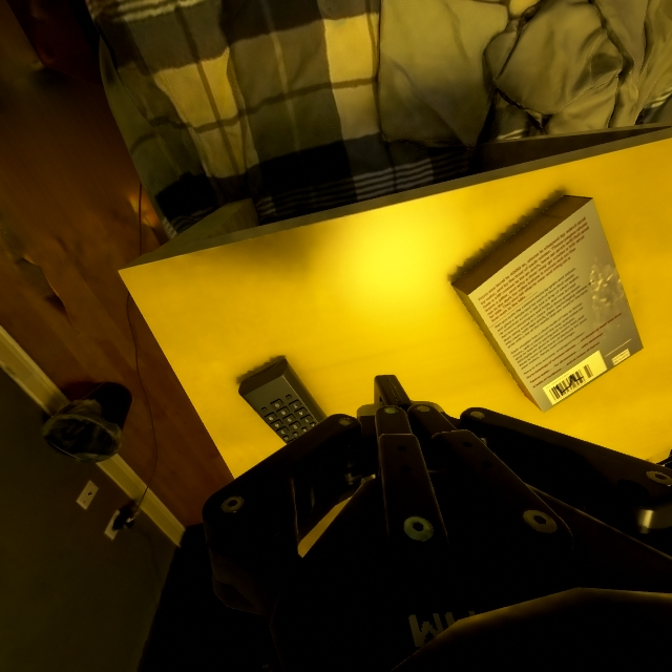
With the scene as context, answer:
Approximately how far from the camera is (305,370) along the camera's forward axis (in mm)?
303

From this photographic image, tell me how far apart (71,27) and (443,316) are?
33.23 inches

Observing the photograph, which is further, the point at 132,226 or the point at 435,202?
the point at 132,226

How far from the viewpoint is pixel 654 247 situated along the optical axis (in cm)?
28.4

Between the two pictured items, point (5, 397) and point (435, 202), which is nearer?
point (435, 202)

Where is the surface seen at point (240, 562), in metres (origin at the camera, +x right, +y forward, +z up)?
(-0.022, 0.073, -0.051)

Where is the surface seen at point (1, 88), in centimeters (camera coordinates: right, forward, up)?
(-102.0, 98.6, 75.4)

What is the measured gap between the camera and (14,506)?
4.029 feet

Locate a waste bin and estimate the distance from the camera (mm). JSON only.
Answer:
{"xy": [75, 426], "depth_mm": 1382}

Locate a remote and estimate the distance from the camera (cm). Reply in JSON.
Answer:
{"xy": [281, 390], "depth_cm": 28.1}

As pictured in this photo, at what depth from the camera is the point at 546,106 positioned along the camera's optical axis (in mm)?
523

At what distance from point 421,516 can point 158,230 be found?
141.2cm

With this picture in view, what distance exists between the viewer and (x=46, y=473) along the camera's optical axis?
1.38 meters

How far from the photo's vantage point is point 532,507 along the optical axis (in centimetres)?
7.0

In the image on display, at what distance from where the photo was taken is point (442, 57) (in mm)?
515

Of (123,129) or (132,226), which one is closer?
(123,129)

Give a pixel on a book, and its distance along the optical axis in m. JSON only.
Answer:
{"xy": [512, 297], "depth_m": 0.258}

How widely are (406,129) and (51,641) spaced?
6.722ft

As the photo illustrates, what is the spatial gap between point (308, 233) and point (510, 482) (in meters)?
0.21

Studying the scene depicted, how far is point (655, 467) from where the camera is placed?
0.285 feet
